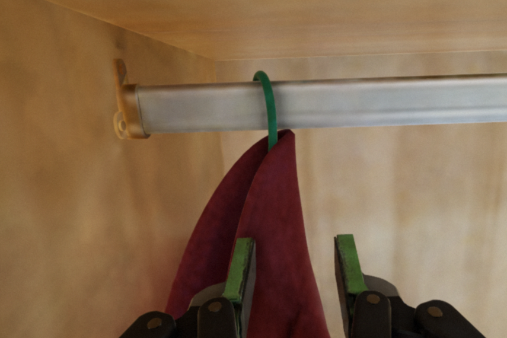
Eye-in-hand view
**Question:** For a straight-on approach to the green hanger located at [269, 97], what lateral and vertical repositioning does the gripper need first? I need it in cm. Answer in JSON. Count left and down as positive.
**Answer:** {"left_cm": 1.3, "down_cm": -6.3}

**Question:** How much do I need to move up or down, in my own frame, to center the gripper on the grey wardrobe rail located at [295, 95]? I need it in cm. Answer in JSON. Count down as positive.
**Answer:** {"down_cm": -6.1}

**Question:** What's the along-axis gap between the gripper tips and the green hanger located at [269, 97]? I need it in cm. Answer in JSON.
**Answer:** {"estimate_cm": 5.6}

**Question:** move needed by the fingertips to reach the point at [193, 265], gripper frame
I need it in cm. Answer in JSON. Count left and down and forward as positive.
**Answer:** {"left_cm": 6.4, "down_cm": 3.7, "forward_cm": 3.9}

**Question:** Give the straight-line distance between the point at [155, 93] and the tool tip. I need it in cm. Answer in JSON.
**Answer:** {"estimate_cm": 12.6}

